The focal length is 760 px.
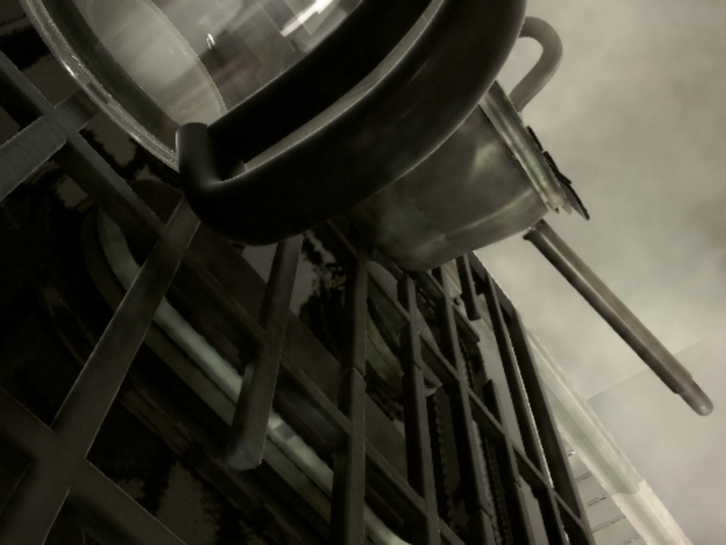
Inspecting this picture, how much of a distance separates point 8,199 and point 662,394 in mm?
826

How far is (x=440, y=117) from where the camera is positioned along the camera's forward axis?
21.1cm

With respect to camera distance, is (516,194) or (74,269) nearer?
(74,269)

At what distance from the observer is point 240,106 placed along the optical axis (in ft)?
0.804

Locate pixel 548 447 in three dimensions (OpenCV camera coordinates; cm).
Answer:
(14.4, 13.6, 59.1)

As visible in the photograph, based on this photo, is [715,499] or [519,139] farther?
[715,499]

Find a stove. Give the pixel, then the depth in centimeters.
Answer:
(553,504), 47.9 centimeters

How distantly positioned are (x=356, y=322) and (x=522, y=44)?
1.586 feet

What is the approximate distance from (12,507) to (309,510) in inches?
8.71

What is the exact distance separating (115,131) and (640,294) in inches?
25.65

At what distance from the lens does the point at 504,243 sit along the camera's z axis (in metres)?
0.839

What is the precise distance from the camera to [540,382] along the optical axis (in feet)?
2.189

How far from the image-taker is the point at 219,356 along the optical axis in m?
0.316

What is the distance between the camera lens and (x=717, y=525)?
102.0 cm

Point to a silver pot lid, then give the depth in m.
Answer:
(506, 123), 0.383 m

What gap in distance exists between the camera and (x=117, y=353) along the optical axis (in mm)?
194

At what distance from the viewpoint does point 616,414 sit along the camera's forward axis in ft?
3.089

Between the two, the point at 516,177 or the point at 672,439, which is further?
the point at 672,439

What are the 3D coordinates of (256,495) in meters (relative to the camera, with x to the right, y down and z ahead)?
(-0.045, 0.094, 0.320)
